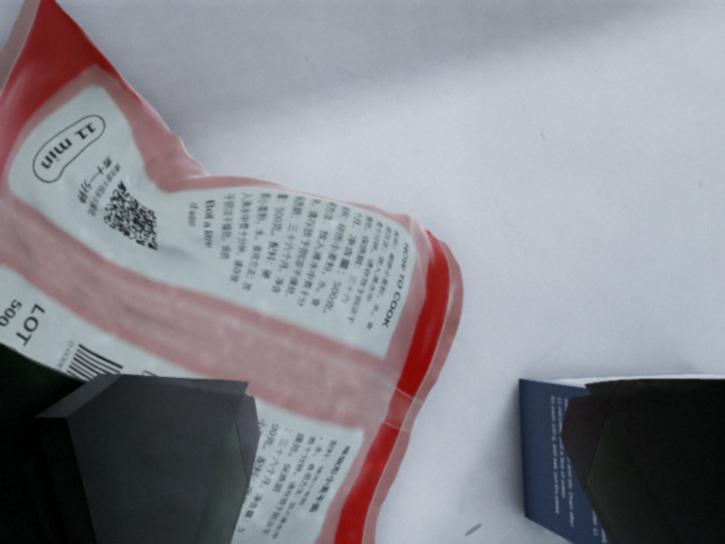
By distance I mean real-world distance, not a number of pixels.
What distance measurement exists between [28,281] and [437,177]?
199mm

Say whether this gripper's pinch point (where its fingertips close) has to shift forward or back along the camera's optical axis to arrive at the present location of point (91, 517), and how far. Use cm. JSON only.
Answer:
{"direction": "back", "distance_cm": 6.8}

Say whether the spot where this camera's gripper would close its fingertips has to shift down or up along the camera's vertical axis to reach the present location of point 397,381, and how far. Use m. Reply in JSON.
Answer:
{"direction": "down", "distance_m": 0.020}

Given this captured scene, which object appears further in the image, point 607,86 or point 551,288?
point 607,86

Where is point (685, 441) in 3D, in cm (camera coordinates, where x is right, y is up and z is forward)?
(4.5, -2.3, 7.2)

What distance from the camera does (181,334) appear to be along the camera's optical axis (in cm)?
17.8

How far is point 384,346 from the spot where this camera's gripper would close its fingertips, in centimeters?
8.5

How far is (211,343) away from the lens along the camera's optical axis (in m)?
0.178

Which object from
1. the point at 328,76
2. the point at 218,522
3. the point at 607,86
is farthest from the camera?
the point at 607,86

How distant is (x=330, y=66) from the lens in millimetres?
274

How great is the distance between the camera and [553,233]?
0.307 meters

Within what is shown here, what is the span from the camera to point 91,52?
7.50 inches

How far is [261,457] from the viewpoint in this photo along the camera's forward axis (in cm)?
17.9

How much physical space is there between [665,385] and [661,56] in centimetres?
36.3

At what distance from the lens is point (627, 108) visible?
1.116 feet

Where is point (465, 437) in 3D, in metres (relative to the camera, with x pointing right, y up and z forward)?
(0.054, -0.087, 0.272)

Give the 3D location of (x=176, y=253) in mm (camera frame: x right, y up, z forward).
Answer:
(-64, 6, 177)

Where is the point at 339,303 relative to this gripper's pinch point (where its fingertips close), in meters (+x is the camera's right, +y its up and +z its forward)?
(-0.018, 0.014, 0.070)

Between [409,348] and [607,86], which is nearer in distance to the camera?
[409,348]

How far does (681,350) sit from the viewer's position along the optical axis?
1.076 ft

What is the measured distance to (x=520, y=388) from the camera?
0.931 feet

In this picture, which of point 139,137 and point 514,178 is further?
point 514,178

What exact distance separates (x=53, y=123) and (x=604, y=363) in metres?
0.300

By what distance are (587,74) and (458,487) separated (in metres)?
0.265

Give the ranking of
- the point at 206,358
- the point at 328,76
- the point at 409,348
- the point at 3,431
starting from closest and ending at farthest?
the point at 3,431 → the point at 206,358 → the point at 409,348 → the point at 328,76

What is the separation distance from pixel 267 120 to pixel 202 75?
0.037m

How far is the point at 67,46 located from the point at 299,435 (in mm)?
164
